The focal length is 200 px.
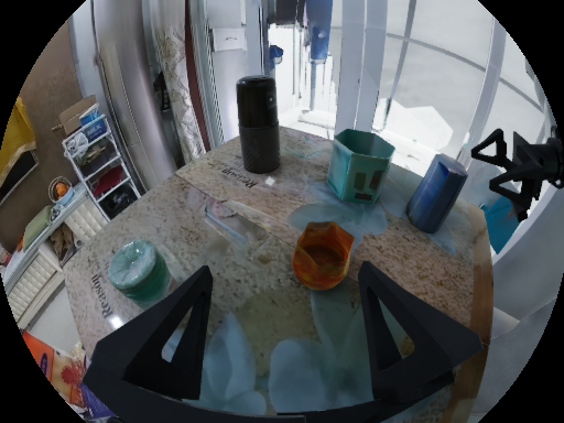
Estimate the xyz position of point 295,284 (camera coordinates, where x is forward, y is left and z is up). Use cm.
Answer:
(22.5, -1.6, -8.7)

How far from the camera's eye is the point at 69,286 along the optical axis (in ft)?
0.609

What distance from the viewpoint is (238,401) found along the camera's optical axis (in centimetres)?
12.9

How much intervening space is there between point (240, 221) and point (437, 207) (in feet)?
1.001

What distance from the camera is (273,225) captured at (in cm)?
29.0

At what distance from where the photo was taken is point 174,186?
14.17 inches

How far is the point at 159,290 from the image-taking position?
16.2 centimetres

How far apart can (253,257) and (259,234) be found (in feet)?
0.126

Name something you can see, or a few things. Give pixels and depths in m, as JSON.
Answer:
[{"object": "orange cup", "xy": [324, 250], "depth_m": 0.256}, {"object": "teal hexagonal tub", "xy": [360, 172], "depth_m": 0.277}, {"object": "green white cup", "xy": [145, 271], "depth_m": 0.146}, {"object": "blue cup", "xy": [440, 192], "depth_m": 0.224}]

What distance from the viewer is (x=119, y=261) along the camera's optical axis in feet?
0.506

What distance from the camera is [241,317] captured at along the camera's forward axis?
196mm

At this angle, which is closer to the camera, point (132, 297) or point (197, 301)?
point (197, 301)

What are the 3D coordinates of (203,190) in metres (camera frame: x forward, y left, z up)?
(0.349, 0.147, 0.040)

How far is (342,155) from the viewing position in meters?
0.286

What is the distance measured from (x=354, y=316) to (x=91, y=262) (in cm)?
41.8

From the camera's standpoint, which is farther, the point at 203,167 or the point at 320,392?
the point at 203,167

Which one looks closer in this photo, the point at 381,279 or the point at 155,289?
the point at 381,279

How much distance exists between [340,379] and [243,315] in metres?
0.127
